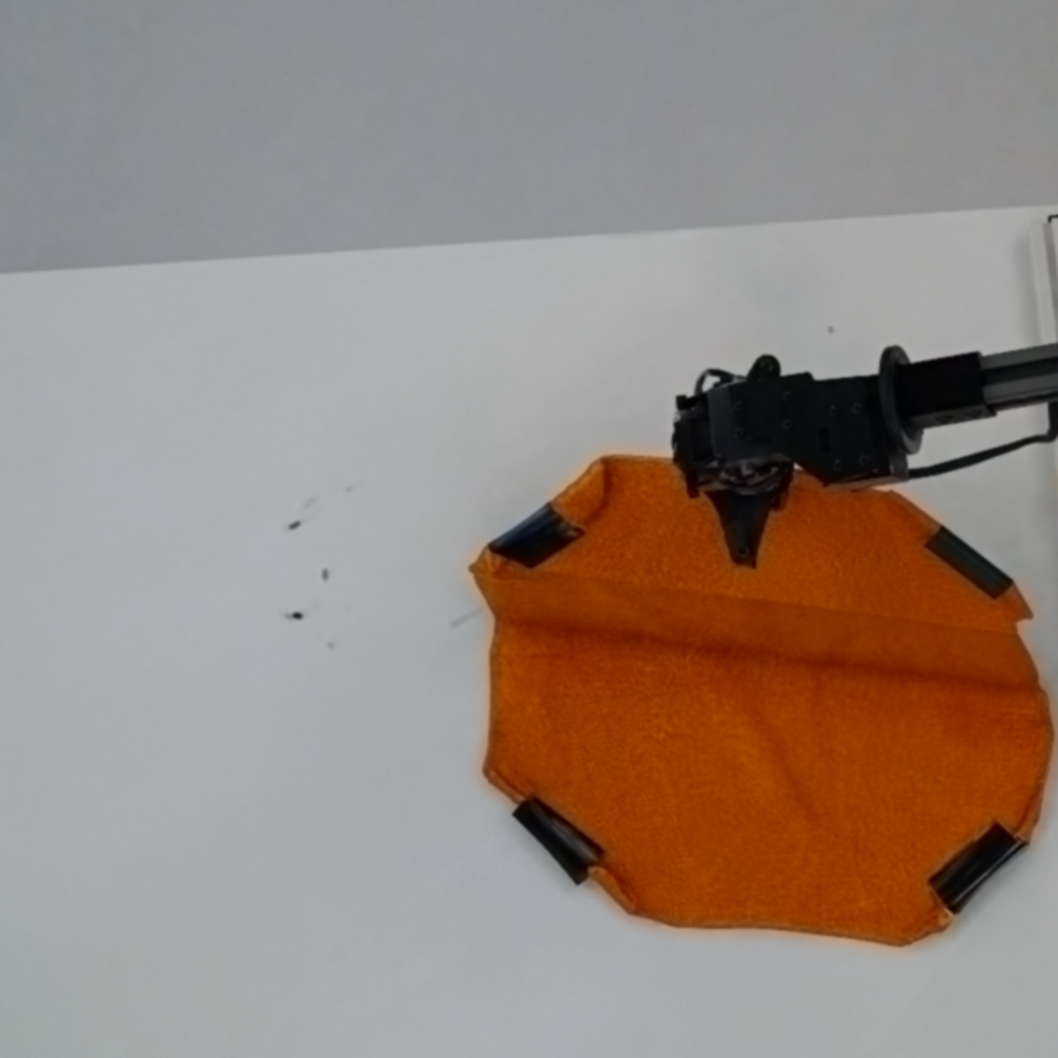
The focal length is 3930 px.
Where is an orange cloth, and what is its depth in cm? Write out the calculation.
Location: (721, 703)
Edge pixels: (489, 676), (1052, 725)
Size in pixels = √((1052 - 489)² + (725 - 676)²) = 565 px
Real size ≈ 29.5 cm
Distance = focal length × real size / size in pixels = 3930 × 29.5 / 565 = 205.2 cm
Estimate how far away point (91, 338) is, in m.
2.135
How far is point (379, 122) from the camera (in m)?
2.969
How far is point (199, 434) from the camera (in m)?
2.115
